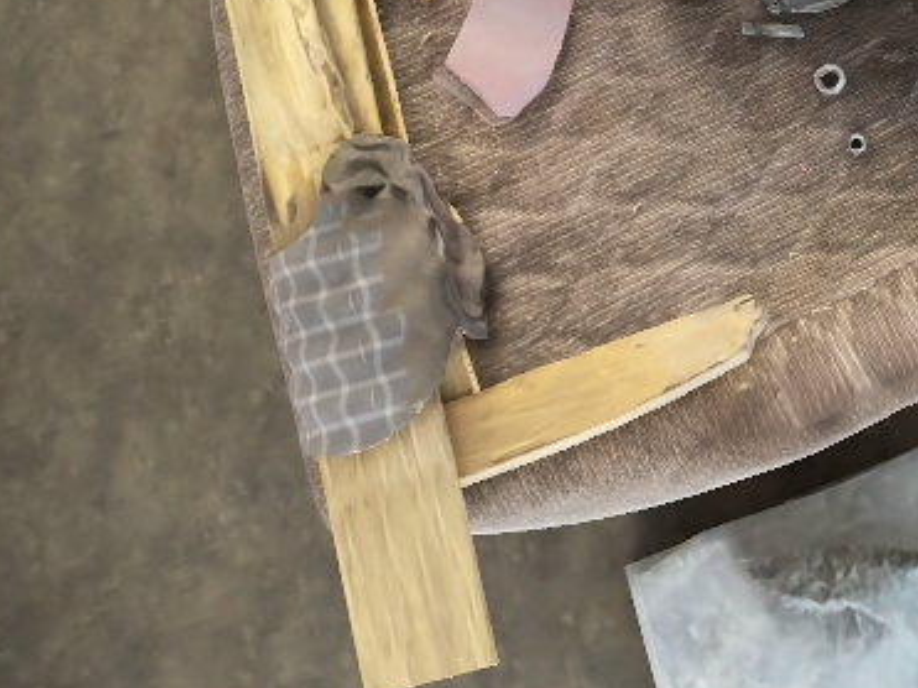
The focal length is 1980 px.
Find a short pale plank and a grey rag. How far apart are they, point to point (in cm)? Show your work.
Short pale plank: pixel (562, 407), depth: about 182.3 cm
Grey rag: pixel (360, 357), depth: about 179.7 cm
Offset across the image: about 18.9 cm
Depth offset = 182.3 - 179.7 = 2.6 cm
Distance = sqrt(offset across the image^2 + depth offset^2) = sqrt(18.9^2 + 2.6^2) = 19.1 cm
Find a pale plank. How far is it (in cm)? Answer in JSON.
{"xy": [332, 97], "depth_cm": 188.5}
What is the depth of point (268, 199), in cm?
186.3
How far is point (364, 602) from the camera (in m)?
1.774
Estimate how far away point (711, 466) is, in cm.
187.3
